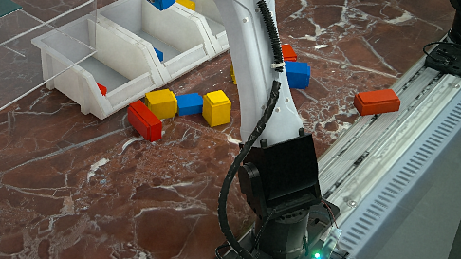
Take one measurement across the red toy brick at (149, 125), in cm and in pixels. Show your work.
True size ≈ 7.1 cm
Endpoints: (129, 105), (161, 138)
Size in pixels = √((161 - 129)² + (138 - 105)²) = 46 px
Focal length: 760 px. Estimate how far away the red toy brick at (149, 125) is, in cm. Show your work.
Depth = focal length · true size / size in pixels = 760 · 7.1 / 46 = 117.3 cm
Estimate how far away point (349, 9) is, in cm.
145.3
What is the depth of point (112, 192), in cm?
104.6
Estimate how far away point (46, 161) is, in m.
1.095
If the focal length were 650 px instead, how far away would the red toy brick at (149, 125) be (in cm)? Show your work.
Depth = focal length · true size / size in pixels = 650 · 7.1 / 46 = 100.3 cm
